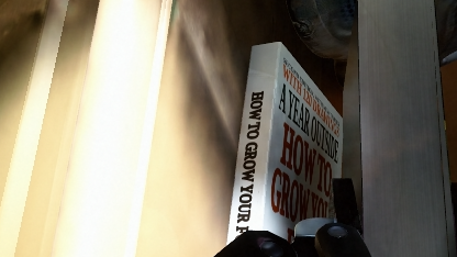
1. Which way should I jog the tool to line it up with the point at (52, 78), left or right?
left
2. Give me the range from the camera to the point at (11, 33).
0.196 meters
3. Move the jaws to point at the point at (11, 33): how far each way?
left by 0.155 meters, then up by 0.056 meters
4. How far ahead of the fingertips is the point at (52, 78), measured along the gripper's pointing direction?
0.026 meters
